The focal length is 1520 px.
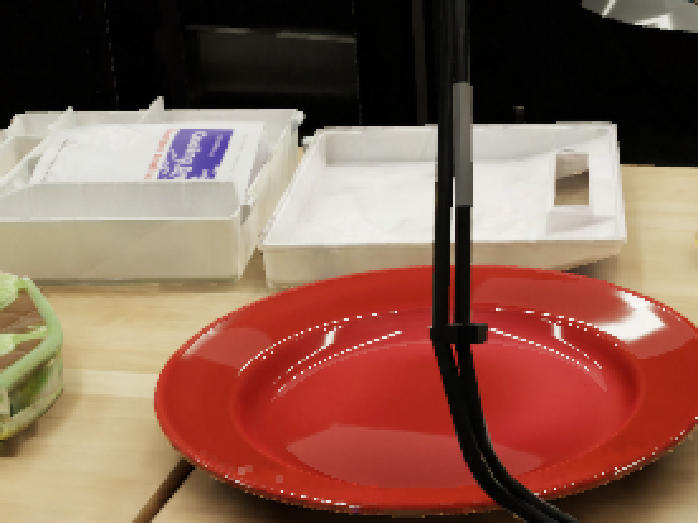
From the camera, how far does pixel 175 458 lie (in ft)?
2.273

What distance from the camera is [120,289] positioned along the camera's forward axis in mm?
894

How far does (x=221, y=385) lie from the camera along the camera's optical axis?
720 mm

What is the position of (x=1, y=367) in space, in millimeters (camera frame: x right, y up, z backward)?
(-161, -50, -722)

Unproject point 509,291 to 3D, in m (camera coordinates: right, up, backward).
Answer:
(0.085, -0.016, -0.798)

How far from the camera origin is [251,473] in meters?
0.626

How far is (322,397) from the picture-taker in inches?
28.78

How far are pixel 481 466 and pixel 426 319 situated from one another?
0.381m

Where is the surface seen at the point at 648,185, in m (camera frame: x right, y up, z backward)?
(0.200, 0.051, -1.008)

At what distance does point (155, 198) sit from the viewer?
906 millimetres

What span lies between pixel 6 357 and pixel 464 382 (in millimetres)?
375

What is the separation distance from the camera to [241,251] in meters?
0.894

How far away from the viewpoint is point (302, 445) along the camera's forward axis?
68.8 centimetres

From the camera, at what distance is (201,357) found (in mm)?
739
